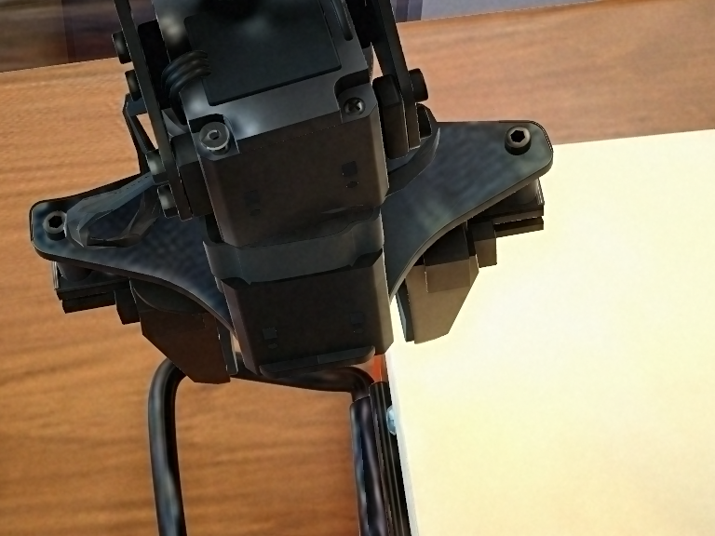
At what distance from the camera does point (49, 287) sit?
0.640m

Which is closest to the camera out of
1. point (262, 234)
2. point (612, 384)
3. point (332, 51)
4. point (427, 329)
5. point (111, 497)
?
point (332, 51)

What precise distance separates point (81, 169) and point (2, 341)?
2.38 inches

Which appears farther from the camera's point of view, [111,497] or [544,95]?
[544,95]

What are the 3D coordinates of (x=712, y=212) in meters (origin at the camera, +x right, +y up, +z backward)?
(0.087, 0.014, -0.540)

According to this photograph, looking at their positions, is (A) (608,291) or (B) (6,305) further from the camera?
(B) (6,305)

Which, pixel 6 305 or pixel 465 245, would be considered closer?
pixel 465 245

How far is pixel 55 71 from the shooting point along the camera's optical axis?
67.5 cm

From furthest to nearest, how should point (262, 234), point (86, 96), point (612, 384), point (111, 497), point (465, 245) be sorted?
point (86, 96)
point (111, 497)
point (612, 384)
point (465, 245)
point (262, 234)

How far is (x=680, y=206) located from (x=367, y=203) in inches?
7.47

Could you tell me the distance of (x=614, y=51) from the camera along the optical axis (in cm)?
68.4

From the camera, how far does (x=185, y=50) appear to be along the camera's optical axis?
34.7 centimetres

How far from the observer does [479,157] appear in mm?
425

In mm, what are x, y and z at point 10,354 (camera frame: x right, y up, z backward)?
(-100, -25, -630)

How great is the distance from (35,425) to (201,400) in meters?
0.047

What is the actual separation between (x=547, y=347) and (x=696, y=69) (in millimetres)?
188

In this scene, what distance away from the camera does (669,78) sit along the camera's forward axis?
2.231 feet

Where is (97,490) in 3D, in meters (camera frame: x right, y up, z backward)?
(-0.073, -0.062, -0.611)

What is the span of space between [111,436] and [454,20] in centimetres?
17.5

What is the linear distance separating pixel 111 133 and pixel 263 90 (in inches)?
12.95

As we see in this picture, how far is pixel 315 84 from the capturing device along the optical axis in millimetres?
342

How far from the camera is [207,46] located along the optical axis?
1.133 ft

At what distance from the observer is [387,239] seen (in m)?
0.418
